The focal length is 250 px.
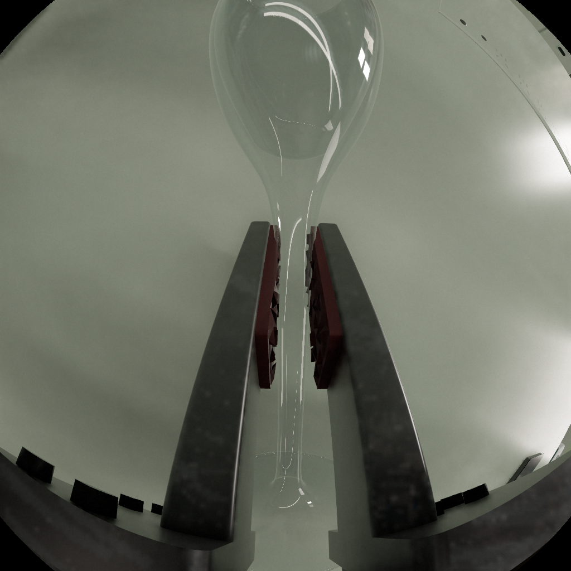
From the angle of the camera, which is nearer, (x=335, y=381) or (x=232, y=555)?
(x=232, y=555)

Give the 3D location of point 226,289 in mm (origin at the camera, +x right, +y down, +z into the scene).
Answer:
(-10, 1, 44)

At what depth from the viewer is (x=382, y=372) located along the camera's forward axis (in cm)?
3.0

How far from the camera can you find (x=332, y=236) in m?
0.06

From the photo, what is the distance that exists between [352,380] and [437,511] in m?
0.02

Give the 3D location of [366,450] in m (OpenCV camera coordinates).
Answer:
(0.009, 0.018, 0.022)

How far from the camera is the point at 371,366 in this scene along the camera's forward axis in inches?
1.22

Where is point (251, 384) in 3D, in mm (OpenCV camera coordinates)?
(-5, 14, 33)

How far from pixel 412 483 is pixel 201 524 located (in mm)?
21

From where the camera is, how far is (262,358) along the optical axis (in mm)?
39

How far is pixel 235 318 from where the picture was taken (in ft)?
0.12

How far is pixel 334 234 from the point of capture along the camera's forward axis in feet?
0.20

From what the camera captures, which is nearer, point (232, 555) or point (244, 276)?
point (232, 555)

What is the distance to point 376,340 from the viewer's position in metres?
0.04

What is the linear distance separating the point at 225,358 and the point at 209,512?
0.02m

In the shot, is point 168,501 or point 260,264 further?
point 260,264

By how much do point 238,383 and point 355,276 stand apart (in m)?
0.03

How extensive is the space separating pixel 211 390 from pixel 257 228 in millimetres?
45

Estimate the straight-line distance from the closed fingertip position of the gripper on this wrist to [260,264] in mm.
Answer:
25

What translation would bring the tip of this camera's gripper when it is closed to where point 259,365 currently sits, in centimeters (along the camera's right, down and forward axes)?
(-0.7, 2.3, -3.3)

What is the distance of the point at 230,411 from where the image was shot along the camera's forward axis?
1.02 inches

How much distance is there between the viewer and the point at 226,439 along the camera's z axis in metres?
0.02

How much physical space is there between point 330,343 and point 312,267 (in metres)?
0.02
